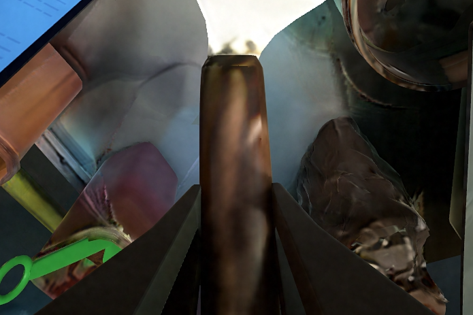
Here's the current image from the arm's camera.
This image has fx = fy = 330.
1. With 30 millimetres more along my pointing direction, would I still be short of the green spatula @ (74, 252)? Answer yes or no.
Yes
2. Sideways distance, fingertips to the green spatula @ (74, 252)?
Left by 4.8 inches
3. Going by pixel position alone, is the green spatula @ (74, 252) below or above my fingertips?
Below
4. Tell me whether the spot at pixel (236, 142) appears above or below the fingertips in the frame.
Above
